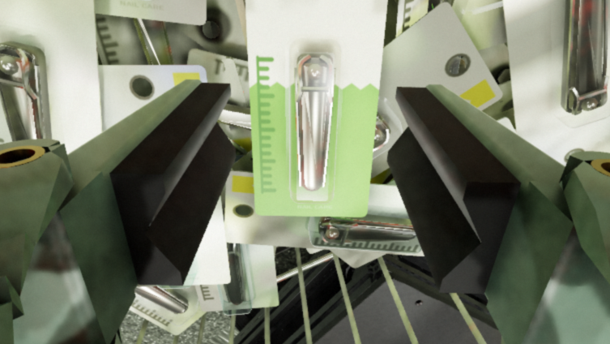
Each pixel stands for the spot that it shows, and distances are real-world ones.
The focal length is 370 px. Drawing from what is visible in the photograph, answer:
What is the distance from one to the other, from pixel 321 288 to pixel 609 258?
551 millimetres

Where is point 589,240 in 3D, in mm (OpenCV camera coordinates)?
(27, 7, 36)

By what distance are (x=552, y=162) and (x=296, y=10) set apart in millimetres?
109

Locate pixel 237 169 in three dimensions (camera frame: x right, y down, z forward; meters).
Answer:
(-0.034, -0.001, 0.189)

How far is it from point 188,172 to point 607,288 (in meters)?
0.070

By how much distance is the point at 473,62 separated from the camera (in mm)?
154

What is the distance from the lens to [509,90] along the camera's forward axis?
191mm

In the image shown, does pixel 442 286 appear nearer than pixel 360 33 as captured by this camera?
Yes

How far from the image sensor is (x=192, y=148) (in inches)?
2.58

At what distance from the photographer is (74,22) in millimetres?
132

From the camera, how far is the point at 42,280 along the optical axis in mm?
46

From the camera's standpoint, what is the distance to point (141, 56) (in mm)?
173

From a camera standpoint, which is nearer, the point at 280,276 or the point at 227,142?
the point at 227,142

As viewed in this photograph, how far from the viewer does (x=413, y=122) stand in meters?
0.079

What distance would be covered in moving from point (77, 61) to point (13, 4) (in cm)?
2.6

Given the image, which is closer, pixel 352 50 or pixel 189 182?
pixel 189 182

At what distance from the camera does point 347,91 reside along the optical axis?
15.0 cm
